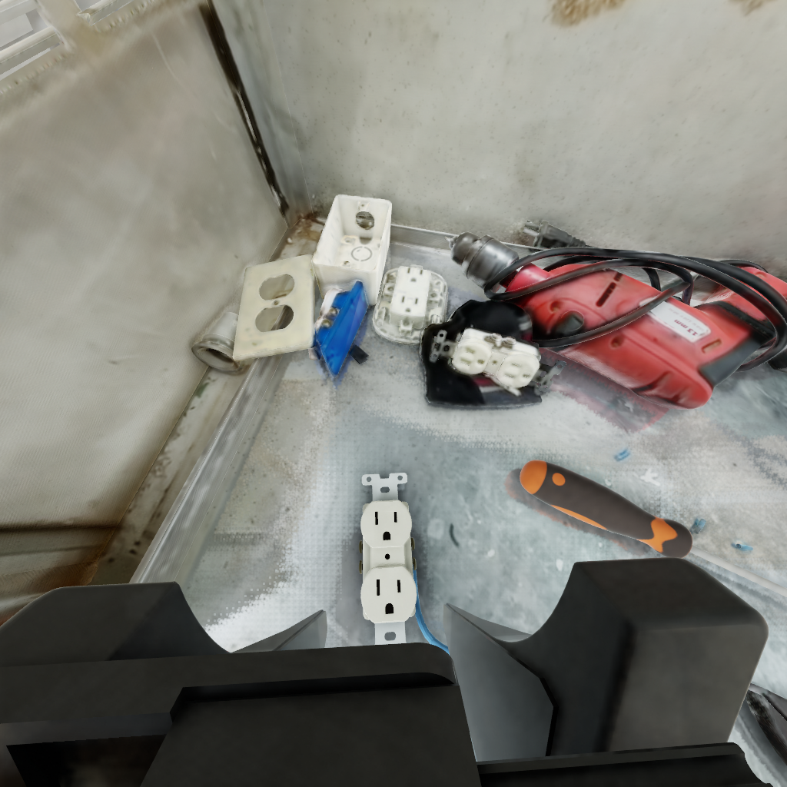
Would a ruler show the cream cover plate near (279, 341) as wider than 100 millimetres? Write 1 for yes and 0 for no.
0
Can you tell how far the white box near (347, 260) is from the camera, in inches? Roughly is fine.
13 inches
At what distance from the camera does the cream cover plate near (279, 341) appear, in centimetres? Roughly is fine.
25 centimetres
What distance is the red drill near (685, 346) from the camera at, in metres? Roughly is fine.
0.23 metres
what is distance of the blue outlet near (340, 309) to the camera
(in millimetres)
260 millimetres
